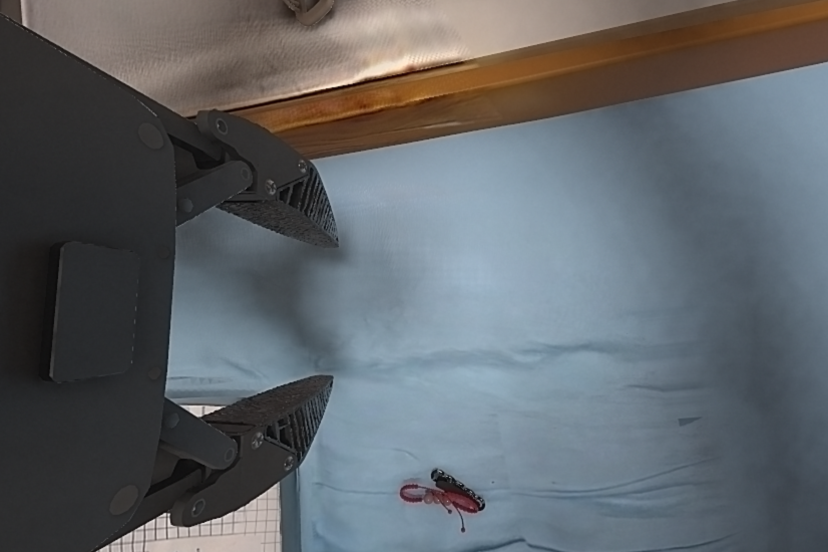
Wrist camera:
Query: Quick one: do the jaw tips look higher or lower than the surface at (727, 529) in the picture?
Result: Higher.
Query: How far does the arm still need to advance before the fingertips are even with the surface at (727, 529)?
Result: 106 mm.
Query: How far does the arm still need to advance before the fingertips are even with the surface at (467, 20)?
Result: 41 mm.
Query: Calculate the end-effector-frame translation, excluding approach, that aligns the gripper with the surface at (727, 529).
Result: Right: 277 mm, then down: 173 mm.
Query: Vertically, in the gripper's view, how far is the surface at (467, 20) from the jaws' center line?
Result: Up: 211 mm.
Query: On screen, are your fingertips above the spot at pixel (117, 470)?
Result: Yes.
